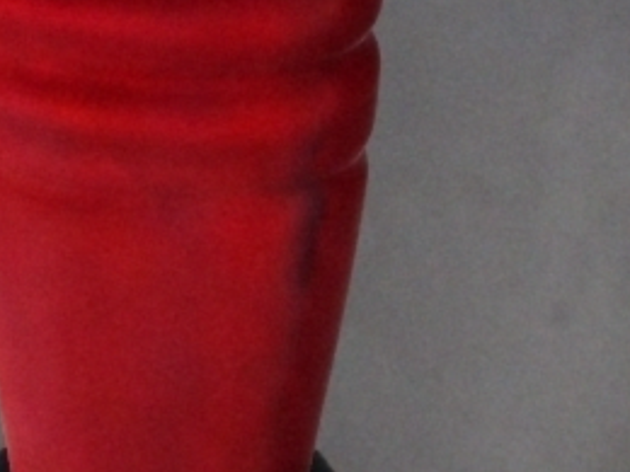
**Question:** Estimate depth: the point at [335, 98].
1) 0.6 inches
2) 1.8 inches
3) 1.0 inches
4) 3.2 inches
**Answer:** 4)

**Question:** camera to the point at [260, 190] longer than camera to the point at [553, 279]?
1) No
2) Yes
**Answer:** 1)

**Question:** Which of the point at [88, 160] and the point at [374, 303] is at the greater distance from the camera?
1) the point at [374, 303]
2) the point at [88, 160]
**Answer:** 1)

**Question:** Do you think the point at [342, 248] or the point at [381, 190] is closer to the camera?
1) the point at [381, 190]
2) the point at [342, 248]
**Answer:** 2)

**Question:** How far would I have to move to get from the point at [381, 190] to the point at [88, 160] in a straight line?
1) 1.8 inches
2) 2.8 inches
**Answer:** 2)

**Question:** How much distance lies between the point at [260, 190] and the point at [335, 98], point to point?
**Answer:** 0.2 inches

